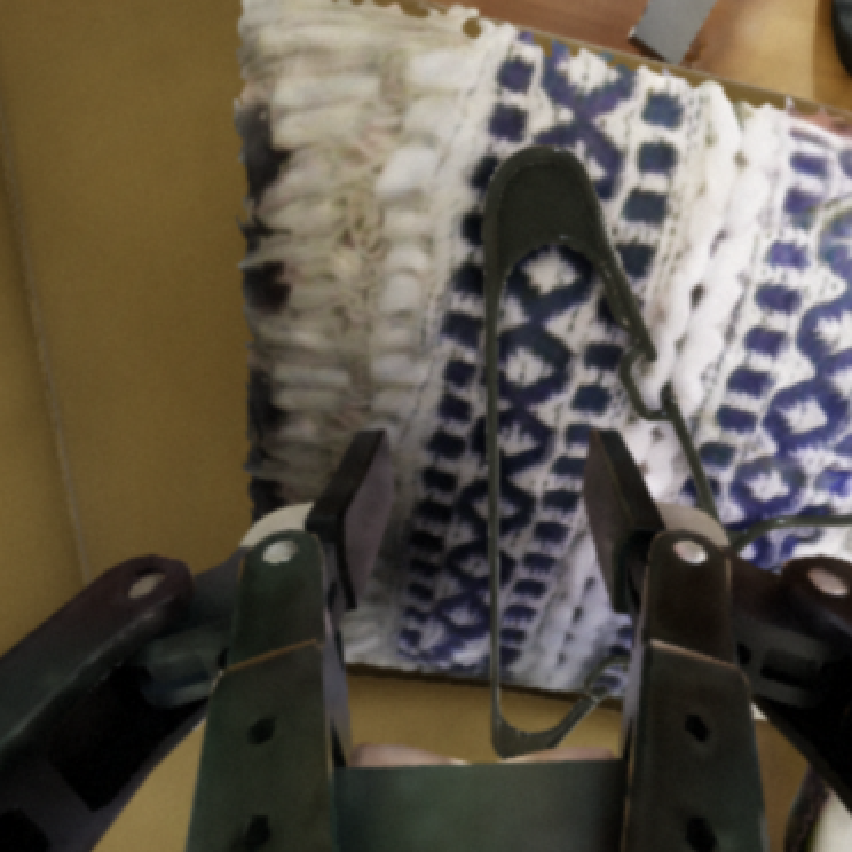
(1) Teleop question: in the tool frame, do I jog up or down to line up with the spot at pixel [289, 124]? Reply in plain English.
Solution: Shift up.
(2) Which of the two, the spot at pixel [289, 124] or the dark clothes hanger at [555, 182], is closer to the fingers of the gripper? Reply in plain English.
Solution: The dark clothes hanger at [555, 182].
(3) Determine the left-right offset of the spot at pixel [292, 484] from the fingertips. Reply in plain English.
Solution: 118 mm to the left or so.
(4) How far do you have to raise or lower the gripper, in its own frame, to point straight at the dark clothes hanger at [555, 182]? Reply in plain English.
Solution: Go 64 mm up.
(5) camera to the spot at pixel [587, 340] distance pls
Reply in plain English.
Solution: About 219 mm.
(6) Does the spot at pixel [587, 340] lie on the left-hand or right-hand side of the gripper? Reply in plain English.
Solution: I'd say right.
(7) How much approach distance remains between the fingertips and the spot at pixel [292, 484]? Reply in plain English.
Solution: The spot at pixel [292, 484] is 120 mm ahead.
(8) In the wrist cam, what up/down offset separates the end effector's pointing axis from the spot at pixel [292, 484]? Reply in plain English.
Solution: Estimate: 98 mm down.
